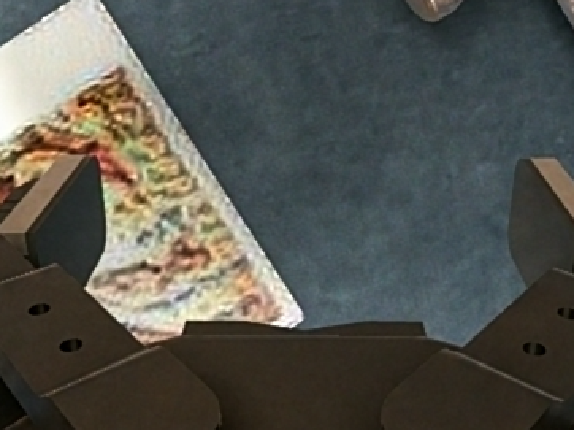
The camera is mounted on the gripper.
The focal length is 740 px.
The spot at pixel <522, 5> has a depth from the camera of 10.4 in.
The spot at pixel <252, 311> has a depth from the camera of 10.7 in.
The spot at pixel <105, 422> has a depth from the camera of 2.7 in.
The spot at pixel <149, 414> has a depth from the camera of 2.7 in.
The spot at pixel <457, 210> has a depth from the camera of 10.6 in.
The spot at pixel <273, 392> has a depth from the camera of 3.3 in.
